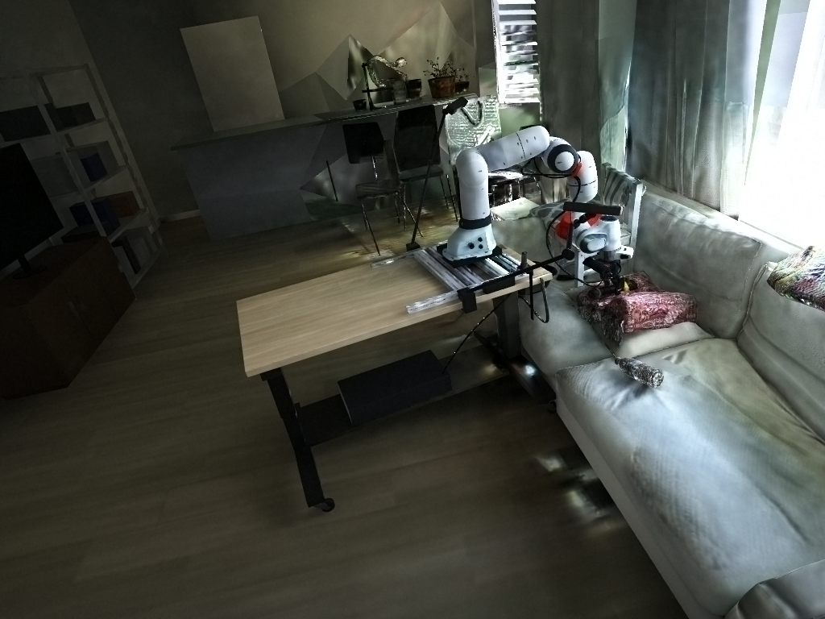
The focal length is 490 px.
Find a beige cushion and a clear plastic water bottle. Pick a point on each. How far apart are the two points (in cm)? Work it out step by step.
Beige cushion: pixel (636, 346), depth ≈ 190.5 cm
Clear plastic water bottle: pixel (636, 370), depth ≈ 173.4 cm
Difference across the image ≈ 10.6 cm
Depth difference = 190.5 − 173.4 = 17.1 cm
Straight-line distance = √(difference across the image² + depth difference²) = √(10.6² + 17.1²) = 20.1 cm
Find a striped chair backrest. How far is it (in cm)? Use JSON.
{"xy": [614, 184], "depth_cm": 221.6}
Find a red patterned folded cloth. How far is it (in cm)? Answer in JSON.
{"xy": [652, 308], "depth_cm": 190.4}
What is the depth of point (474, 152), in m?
1.853
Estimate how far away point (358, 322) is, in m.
1.757
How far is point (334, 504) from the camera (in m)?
1.964
